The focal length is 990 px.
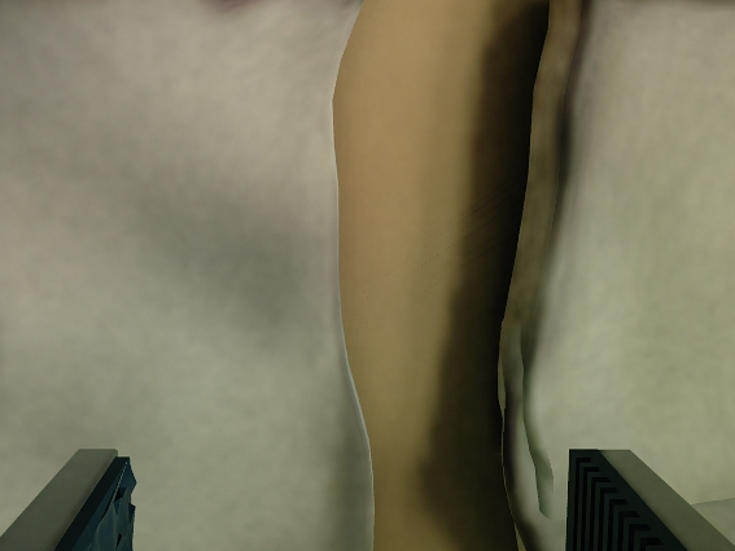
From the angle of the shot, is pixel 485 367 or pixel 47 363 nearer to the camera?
pixel 47 363

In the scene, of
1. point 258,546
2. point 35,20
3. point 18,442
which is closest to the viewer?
point 35,20

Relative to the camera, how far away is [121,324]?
0.566ft

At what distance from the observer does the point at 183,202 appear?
17.0cm

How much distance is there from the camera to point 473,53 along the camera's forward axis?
19.5 centimetres

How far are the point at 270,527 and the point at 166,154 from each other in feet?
0.253

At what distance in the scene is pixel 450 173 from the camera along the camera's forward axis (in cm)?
19.9

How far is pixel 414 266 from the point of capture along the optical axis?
0.201 metres

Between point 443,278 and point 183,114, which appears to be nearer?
point 183,114

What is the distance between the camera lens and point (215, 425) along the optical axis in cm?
18.5

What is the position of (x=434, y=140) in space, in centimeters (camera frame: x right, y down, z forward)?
(1.3, -2.7, 19.6)

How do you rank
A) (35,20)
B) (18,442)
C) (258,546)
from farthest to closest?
(258,546)
(18,442)
(35,20)

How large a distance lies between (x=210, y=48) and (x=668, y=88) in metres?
0.085

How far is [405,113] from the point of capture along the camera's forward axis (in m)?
0.193

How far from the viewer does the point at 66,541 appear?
109mm

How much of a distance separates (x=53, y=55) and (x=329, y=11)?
0.045m

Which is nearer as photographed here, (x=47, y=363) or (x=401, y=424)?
(x=47, y=363)

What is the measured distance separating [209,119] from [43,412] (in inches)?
2.34

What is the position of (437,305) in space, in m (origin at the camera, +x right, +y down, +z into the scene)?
(0.014, 0.006, 0.205)

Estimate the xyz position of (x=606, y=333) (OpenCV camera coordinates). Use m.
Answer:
(0.047, 0.011, 0.197)

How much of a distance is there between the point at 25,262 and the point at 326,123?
2.22 inches

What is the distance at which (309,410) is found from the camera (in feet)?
0.621

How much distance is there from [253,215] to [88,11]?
0.044 metres
